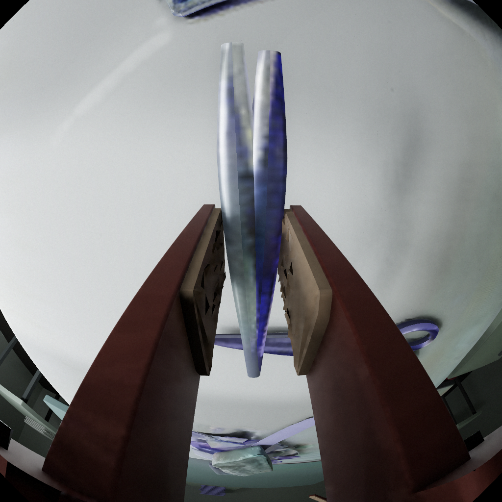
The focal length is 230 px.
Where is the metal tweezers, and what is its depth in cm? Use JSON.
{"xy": [259, 144], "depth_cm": 5.2}
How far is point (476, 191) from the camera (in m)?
0.117
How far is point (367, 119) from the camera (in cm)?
10.3
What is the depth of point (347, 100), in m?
0.098
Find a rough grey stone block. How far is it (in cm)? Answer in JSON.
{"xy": [249, 463], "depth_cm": 30.5}
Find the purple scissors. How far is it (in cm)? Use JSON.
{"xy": [427, 327], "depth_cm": 17.0}
